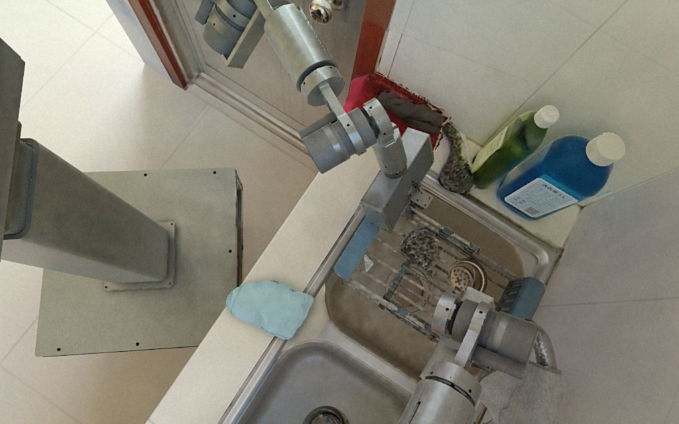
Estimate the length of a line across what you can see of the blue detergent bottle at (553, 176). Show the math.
Actual span: about 11.4 cm
Edges: (536, 152), (573, 204)
Apparent span = sqrt((573 - 536)^2 + (204 - 152)^2) = 64 px
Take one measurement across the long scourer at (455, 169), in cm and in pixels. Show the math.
Actual span: about 13.6 cm
Edges: (454, 192), (459, 131)
Apparent span = sqrt((459 - 454)^2 + (192 - 131)^2) = 61 px
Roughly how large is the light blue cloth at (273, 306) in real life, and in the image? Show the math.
Actual span: about 14.3 cm
Edges: (234, 288), (303, 320)
Apparent span = sqrt((303 - 234)^2 + (320 - 288)^2) = 76 px
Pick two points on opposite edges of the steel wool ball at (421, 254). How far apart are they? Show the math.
Actual span: about 6.8 cm
Edges: (414, 264), (435, 238)
Apparent span = sqrt((435 - 414)^2 + (264 - 238)^2) = 33 px
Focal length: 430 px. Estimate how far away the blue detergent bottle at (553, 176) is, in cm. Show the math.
Distance from the camera = focal length * actual span / apparent span = 430 * 11.4 / 64 = 76.6 cm
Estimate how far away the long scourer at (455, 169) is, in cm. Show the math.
Distance from the camera = focal length * actual span / apparent span = 430 * 13.6 / 61 = 95.9 cm
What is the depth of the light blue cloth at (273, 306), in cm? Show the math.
Distance from the camera = focal length * actual span / apparent span = 430 * 14.3 / 76 = 80.9 cm
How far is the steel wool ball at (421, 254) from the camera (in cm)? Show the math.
Distance from the camera = focal length * actual span / apparent span = 430 * 6.8 / 33 = 88.6 cm
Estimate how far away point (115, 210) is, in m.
0.891
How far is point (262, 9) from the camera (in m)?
0.664
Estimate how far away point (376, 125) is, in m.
0.596
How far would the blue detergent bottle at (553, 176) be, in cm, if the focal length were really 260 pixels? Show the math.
Distance from the camera = focal length * actual span / apparent span = 260 * 11.4 / 64 = 46.3 cm
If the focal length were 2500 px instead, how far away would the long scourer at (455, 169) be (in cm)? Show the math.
Distance from the camera = focal length * actual span / apparent span = 2500 * 13.6 / 61 = 557.4 cm
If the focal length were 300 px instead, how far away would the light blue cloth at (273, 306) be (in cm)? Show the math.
Distance from the camera = focal length * actual span / apparent span = 300 * 14.3 / 76 = 56.4 cm
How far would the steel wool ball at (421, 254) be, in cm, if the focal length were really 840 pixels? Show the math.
Distance from the camera = focal length * actual span / apparent span = 840 * 6.8 / 33 = 173.1 cm
